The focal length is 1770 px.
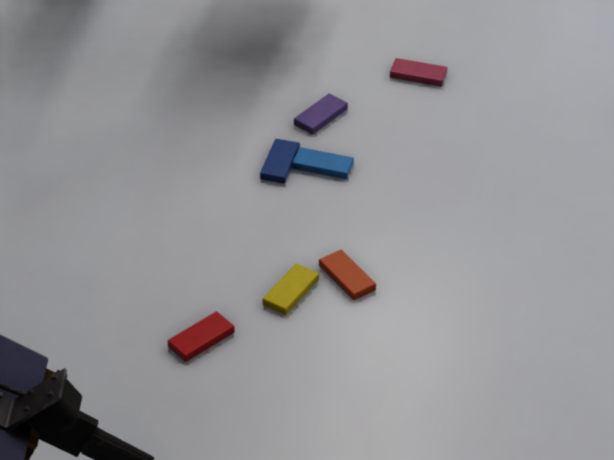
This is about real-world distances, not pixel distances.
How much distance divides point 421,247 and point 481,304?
0.228 feet

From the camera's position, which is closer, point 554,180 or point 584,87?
point 554,180

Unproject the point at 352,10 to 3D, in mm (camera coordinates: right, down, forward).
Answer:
(38, -184, 1482)

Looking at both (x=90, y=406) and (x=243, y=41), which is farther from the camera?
(x=243, y=41)

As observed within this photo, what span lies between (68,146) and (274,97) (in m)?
0.17

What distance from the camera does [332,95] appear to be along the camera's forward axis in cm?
138.3

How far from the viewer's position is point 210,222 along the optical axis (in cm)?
128.1

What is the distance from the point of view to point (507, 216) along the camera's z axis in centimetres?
128.9

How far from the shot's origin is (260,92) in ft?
4.58

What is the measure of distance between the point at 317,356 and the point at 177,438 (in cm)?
11.6

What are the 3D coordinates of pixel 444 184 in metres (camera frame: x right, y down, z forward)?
(0.102, -0.034, 1.315)

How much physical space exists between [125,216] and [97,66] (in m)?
0.18

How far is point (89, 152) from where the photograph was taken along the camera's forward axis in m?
1.34

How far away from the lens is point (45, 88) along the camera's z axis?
1.40 metres

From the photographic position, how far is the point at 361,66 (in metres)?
1.42

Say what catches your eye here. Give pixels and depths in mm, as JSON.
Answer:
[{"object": "purple domino", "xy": [327, 104], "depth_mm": 1374}, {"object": "orange domino", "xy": [332, 265], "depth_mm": 1237}, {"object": "light blue domino", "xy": [324, 160], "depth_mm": 1323}, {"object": "yellow domino", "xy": [299, 279], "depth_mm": 1226}, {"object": "dark blue domino", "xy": [279, 163], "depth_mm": 1320}, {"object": "dark pink domino", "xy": [437, 78], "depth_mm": 1400}]

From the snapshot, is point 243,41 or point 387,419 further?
point 243,41

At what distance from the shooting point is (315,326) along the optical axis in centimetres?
120.3
